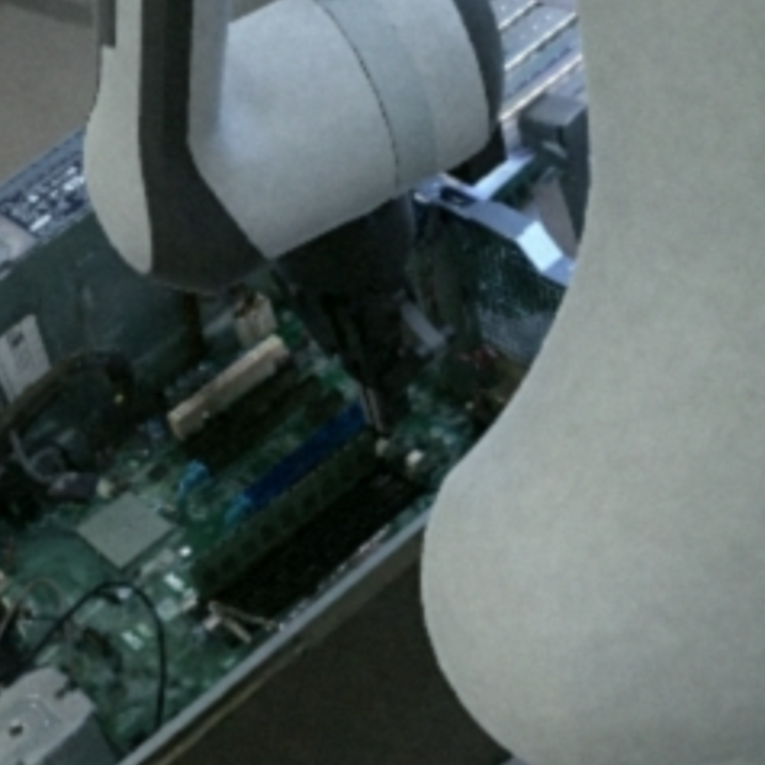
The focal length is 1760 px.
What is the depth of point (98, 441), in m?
1.065
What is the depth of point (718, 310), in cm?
40.0
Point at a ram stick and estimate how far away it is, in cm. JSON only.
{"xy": [220, 557], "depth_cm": 95.3}
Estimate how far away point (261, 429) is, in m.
1.043
